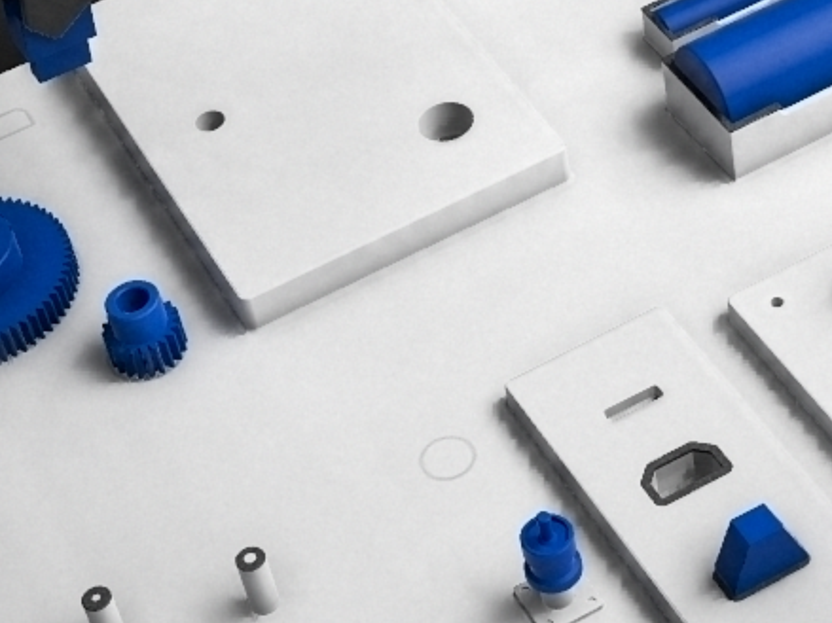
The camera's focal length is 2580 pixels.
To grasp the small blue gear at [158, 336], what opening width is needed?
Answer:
0.022 metres
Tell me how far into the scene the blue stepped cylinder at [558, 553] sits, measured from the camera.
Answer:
0.628 metres
